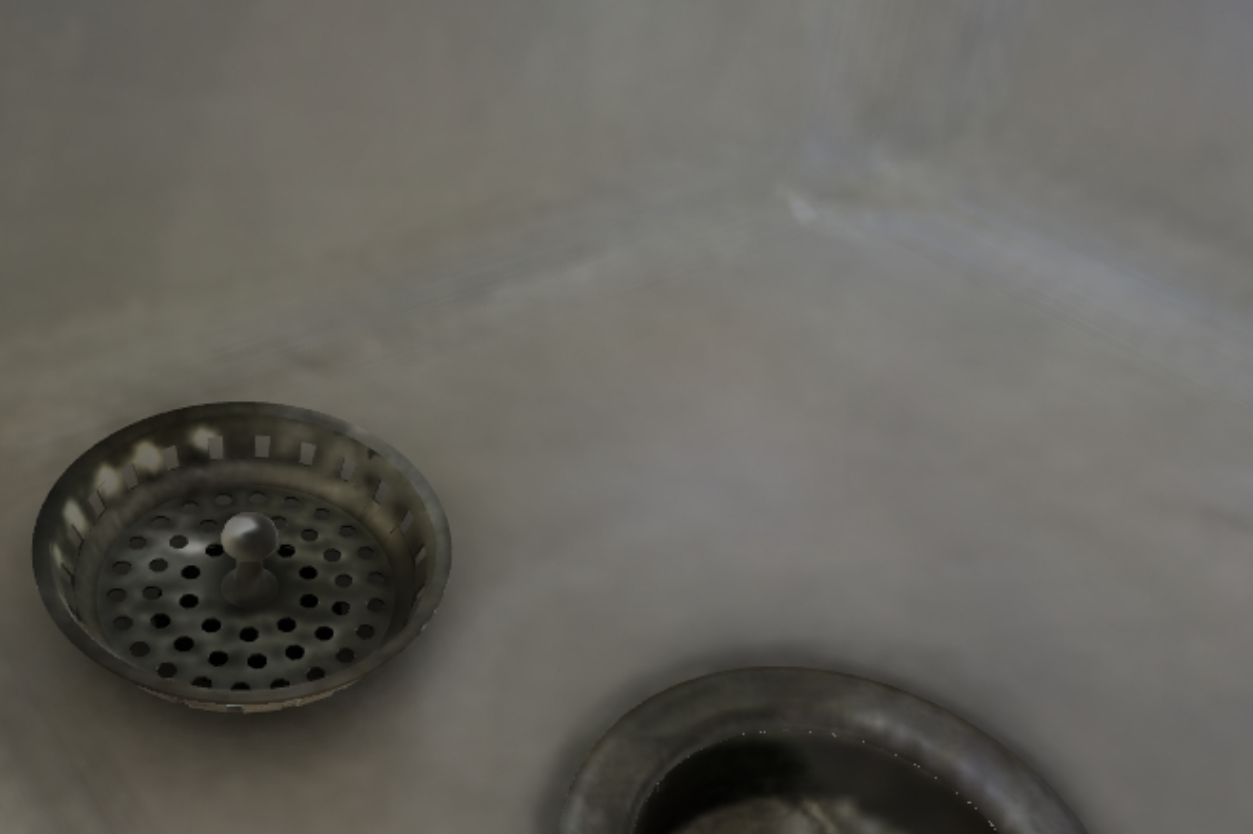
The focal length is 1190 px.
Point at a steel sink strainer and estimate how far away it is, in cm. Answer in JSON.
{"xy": [240, 585], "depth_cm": 25.2}
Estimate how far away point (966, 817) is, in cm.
26.2
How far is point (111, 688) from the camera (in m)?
0.249
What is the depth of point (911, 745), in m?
0.267
